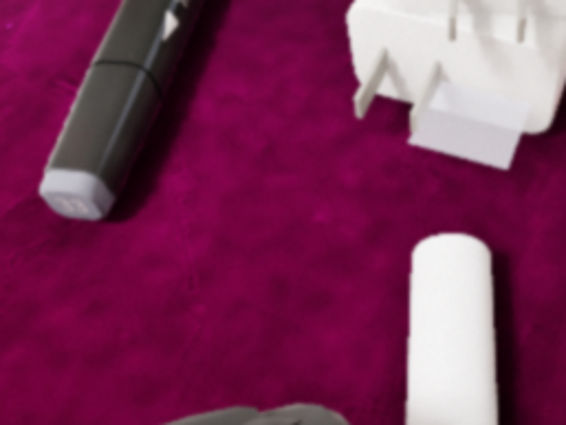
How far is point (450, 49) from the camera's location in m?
0.147

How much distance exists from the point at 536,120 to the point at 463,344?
0.198 feet

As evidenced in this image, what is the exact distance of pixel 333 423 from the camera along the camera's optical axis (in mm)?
83

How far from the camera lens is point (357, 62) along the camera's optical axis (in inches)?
6.51

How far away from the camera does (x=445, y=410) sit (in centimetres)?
11.3

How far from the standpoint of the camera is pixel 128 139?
16.6 cm

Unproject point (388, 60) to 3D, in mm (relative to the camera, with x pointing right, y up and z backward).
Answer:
(24, 34, -159)

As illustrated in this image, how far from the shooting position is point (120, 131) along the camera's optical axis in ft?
0.535

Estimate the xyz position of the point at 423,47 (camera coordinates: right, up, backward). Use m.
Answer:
(0.030, 0.036, -0.151)

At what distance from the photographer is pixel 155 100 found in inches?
6.87

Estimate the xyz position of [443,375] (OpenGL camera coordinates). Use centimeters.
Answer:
(2.7, -2.7, -11.7)

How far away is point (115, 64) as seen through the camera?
172mm

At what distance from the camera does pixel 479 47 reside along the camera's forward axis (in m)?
0.143
